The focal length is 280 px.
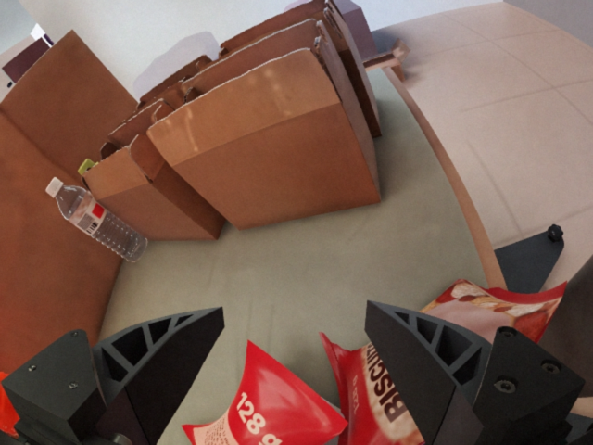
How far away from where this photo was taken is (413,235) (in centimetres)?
27.6

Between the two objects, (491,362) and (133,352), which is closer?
(491,362)

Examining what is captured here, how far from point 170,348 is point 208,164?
9.63 inches

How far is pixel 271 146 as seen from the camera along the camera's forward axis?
0.262 meters

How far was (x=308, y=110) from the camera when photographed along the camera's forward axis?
0.225 metres

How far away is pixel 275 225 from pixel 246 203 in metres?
0.055

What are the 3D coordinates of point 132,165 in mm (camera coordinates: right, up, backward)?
(-205, 71, -303)

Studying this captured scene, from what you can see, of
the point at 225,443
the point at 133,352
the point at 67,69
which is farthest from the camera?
the point at 67,69

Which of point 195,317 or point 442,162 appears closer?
point 195,317

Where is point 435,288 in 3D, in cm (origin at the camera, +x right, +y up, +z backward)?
(13.1, -6.2, -23.5)

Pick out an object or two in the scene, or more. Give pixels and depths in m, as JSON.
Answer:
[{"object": "clear water bottle", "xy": [121, 241], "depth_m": 0.453}, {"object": "brown cardboard box", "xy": [260, 115], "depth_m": 0.234}]

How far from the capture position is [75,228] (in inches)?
17.16

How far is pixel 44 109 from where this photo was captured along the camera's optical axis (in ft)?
1.179

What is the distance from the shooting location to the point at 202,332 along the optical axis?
9.9 cm

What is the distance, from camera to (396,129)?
1.224ft

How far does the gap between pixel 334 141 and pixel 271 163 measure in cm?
7.1

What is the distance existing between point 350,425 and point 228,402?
15.8 centimetres

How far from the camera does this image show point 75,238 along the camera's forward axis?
433mm
